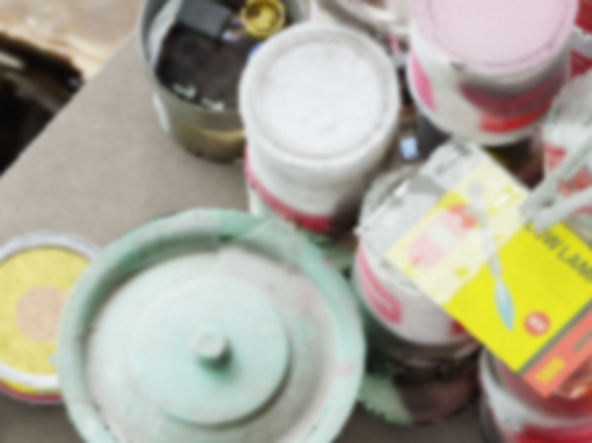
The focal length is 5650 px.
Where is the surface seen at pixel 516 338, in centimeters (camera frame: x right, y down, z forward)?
(14.6, 7.7, 374.6)

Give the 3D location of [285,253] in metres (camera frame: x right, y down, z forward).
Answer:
(-0.007, 0.022, 3.908)

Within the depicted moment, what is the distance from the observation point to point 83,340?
388.8cm

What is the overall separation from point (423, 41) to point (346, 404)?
0.981 ft

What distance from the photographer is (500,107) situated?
3740 mm

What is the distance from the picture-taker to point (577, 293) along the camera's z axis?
12.310ft

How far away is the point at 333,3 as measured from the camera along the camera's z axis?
3863 mm

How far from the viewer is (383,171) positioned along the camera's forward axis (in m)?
3.854

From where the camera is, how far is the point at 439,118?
378.6 cm

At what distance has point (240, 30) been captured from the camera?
3.983 meters

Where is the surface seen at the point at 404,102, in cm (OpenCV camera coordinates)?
(7.6, -8.3, 394.1)

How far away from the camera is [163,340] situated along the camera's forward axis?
3877mm

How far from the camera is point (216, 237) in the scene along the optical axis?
12.855 ft
